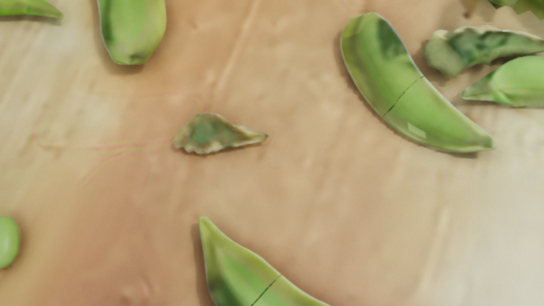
I'd like the distance from the camera to the green plant scrap at (441,47). -> 177 millimeters
I'd like the distance from the camera to the surface at (541,12). -> 190 millimeters
I'd like the distance from the camera to the surface at (133,6). -> 180 millimeters
